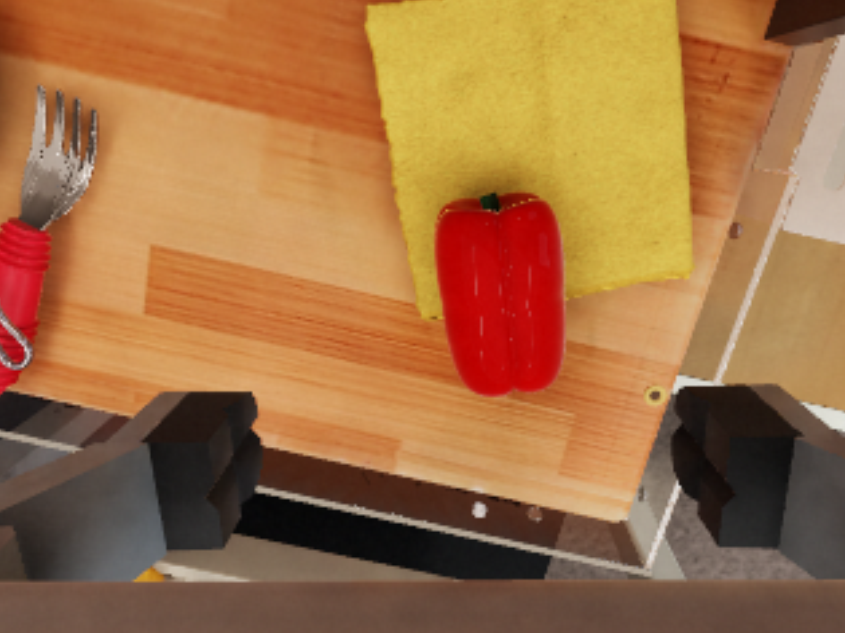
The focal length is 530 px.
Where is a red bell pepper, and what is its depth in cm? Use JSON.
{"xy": [519, 293], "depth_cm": 16.9}
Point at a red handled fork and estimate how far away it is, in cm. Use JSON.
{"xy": [17, 264], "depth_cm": 20.8}
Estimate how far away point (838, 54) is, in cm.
17.5
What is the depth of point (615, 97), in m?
0.191
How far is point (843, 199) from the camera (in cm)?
18.6
